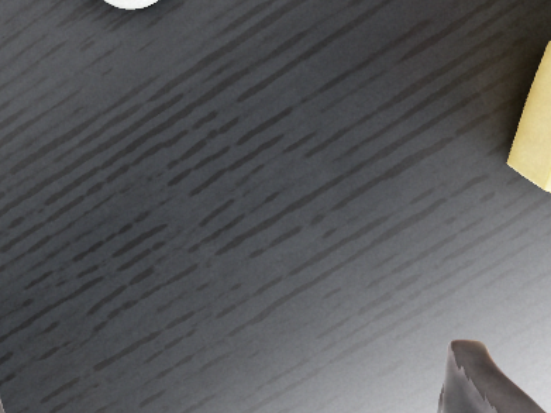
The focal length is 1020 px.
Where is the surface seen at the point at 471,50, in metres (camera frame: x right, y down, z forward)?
(0.051, -0.040, 0.268)

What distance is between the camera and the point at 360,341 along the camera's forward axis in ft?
0.941

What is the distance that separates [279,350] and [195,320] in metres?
0.025

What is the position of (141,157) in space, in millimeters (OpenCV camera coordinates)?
(-36, -13, 272)

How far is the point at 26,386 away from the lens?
11.29 inches

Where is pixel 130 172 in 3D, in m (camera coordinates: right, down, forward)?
(-0.039, -0.009, 0.272)

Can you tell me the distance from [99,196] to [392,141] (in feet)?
0.261

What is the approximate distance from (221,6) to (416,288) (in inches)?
3.66

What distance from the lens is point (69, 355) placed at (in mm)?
285

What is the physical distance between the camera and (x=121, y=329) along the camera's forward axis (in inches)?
11.16

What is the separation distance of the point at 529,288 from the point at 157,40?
12.2 centimetres

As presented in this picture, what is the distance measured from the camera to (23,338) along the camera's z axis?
0.283 meters

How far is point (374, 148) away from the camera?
27.3 cm

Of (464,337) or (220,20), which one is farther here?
(464,337)

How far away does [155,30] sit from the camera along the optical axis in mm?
263

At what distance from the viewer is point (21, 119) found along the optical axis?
268 millimetres

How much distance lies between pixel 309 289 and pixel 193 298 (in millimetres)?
32

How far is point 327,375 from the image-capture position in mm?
289

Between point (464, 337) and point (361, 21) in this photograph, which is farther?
point (464, 337)

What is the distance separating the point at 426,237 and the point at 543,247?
0.106 ft
